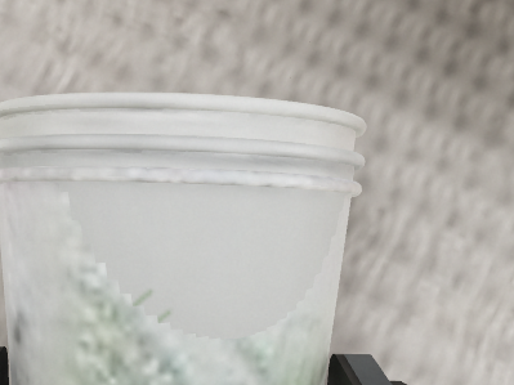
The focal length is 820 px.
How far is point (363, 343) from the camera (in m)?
0.194
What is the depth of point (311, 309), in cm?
13.9
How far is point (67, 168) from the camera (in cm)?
12.7
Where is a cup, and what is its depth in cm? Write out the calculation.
Pixel: (218, 274)
Endpoints: (195, 333), (202, 184)
Apparent size = √((202 − 195)² + (333 − 184)²) = 149 px
True size ≈ 2.3 cm
Distance from the camera = focal length × true size ÷ apparent size = 820 × 2.3 ÷ 149 = 12.7 cm
